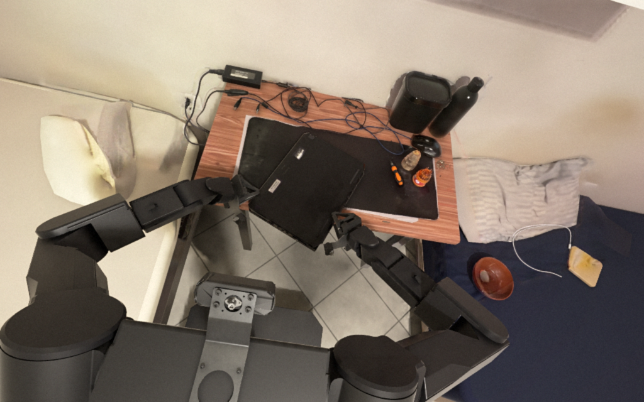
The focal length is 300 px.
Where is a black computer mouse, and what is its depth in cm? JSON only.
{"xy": [431, 146], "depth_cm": 116.1}
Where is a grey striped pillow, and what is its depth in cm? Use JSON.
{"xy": [554, 194], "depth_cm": 149.3}
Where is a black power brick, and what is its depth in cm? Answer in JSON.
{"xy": [244, 73], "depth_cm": 116.4}
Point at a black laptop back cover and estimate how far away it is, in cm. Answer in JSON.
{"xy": [305, 212], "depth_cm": 97.2}
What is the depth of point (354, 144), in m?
1.148
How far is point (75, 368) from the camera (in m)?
0.342
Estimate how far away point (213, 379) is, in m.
0.353
